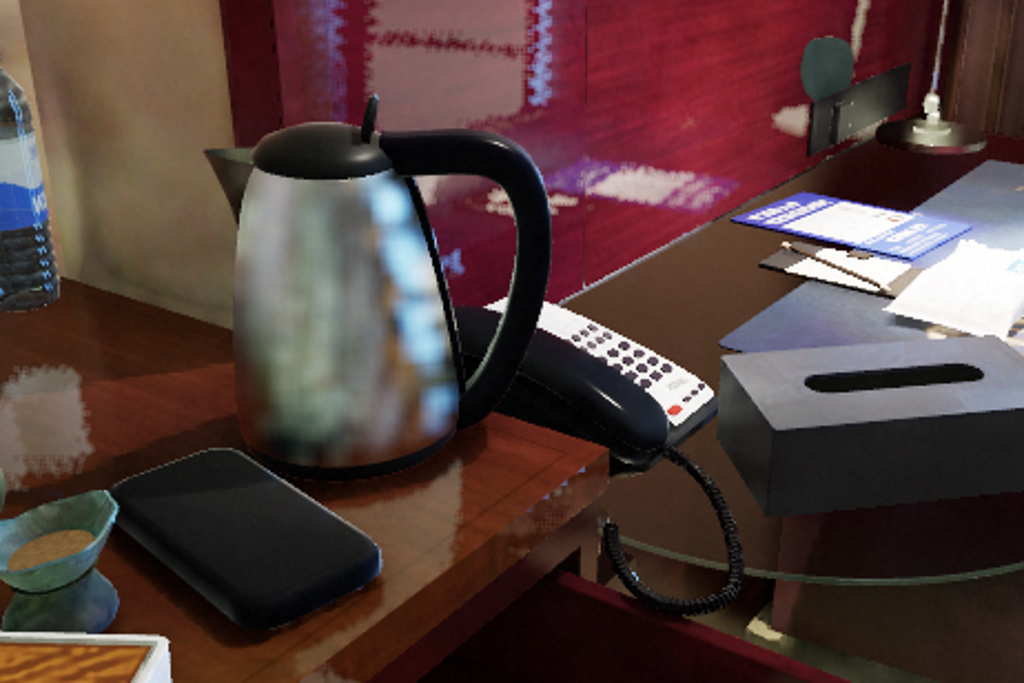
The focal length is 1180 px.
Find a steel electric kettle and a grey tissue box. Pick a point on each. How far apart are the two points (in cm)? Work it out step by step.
Steel electric kettle: pixel (329, 296), depth ≈ 71.2 cm
Grey tissue box: pixel (816, 413), depth ≈ 86.6 cm
Offset in the image plane ≈ 33.3 cm
Depth offset = 86.6 - 71.2 = 15.4 cm
Straight-line distance = √(offset in the image plane² + depth offset²) = √(33.3² + 15.4²) = 36.7 cm
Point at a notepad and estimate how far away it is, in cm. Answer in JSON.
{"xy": [883, 273], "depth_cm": 133.8}
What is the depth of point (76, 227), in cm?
107.0
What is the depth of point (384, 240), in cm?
72.1
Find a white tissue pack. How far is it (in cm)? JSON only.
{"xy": [982, 291], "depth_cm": 119.7}
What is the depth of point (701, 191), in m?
1.501
